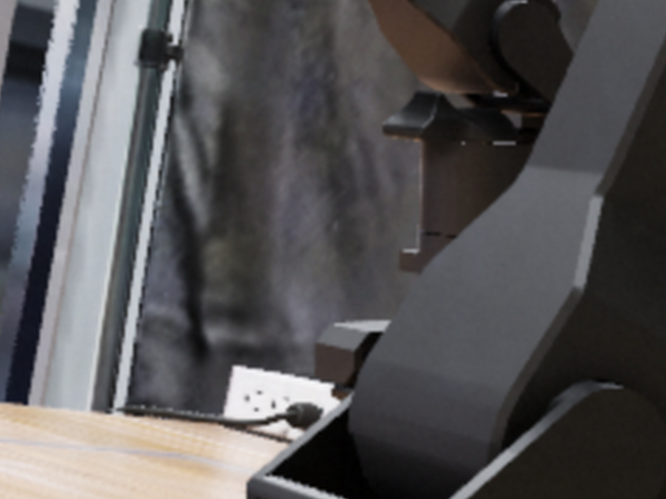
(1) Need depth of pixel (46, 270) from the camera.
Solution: 3.14 meters
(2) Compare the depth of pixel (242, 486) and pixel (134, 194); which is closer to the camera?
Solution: pixel (242, 486)
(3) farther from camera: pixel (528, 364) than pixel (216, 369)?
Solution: nope
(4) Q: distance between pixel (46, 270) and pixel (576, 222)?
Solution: 2.60 meters
